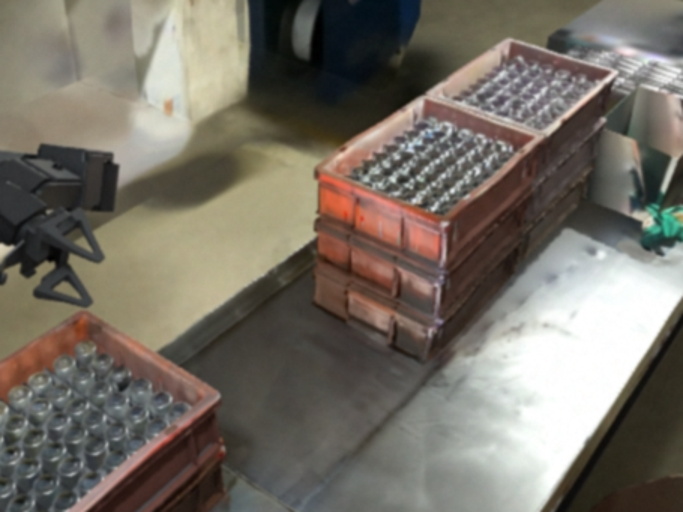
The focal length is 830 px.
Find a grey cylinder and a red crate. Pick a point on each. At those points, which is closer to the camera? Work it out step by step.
Grey cylinder: at (44, 494), depth: about 109.4 cm
Red crate: at (352, 203), depth: about 162.6 cm
Depths: 109.4 < 162.6
Closer: grey cylinder
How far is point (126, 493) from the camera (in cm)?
112.4
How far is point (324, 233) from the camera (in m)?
1.691
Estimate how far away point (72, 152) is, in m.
1.338
